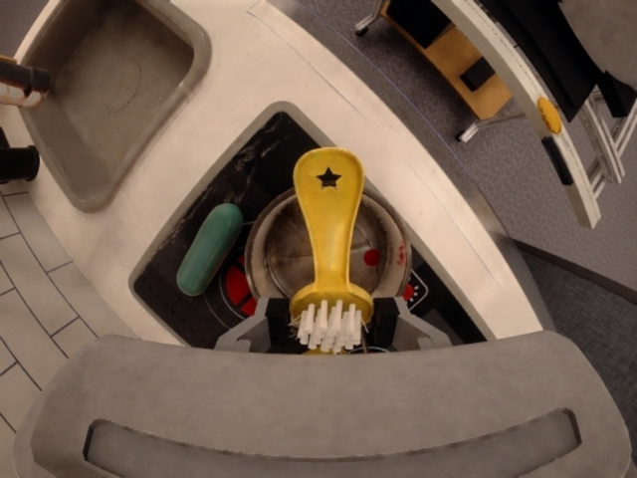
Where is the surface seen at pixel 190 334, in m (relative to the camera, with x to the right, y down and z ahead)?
(-0.103, 0.077, 0.205)

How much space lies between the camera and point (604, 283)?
241 mm

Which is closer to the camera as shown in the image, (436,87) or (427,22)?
(427,22)

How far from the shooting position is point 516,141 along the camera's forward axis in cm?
77.4

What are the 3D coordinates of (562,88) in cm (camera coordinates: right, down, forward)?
(20.8, -12.8, 15.3)

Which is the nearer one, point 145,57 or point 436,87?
point 145,57

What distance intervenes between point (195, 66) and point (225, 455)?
21.4 centimetres

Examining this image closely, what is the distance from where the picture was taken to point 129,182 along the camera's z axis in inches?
7.20

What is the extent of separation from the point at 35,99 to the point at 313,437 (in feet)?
0.702

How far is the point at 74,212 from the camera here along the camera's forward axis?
0.614 feet

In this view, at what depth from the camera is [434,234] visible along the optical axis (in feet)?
0.629

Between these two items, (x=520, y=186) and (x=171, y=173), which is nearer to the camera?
(x=171, y=173)

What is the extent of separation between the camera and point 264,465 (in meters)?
0.053

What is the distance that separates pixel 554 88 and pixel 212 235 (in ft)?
0.964

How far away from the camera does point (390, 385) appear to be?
0.074 meters

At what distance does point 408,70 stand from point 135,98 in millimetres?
781

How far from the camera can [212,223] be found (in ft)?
0.533
